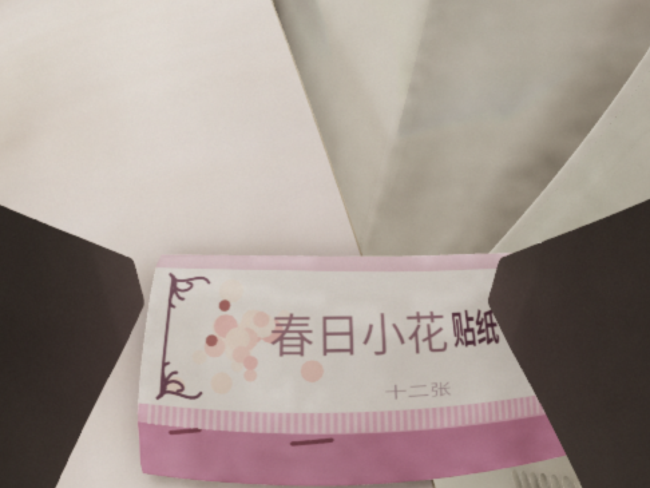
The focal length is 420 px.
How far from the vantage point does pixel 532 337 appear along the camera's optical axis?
0.066 metres

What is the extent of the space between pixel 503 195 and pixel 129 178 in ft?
0.716

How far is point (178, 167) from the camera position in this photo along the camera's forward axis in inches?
5.46

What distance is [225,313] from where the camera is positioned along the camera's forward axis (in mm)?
113

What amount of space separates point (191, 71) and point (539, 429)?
0.179 meters

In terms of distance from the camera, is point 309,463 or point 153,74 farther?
point 153,74

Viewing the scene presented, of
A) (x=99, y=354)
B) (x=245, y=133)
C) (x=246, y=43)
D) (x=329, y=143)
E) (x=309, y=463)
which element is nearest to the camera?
(x=99, y=354)

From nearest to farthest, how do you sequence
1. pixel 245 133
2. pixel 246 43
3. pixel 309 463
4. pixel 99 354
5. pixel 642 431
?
pixel 642 431 < pixel 99 354 < pixel 309 463 < pixel 245 133 < pixel 246 43

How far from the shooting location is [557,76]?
0.501 ft

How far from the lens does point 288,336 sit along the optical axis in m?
0.111

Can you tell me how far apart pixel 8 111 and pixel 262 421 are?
17.4 centimetres

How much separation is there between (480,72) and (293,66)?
74 millimetres

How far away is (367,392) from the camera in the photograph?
0.343 ft

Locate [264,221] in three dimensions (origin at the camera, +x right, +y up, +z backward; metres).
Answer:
(-0.019, 0.007, -0.131)

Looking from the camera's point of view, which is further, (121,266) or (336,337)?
(336,337)

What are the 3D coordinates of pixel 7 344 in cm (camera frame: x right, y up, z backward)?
(-3.8, -1.3, -4.0)

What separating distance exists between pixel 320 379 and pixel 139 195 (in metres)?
0.085

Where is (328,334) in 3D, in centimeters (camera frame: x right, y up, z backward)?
(0.1, -2.4, -11.1)

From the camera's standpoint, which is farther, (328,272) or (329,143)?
(329,143)

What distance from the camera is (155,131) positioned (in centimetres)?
14.5

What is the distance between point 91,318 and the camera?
61mm

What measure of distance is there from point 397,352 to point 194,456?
6.0cm

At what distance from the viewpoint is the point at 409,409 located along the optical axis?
103 millimetres
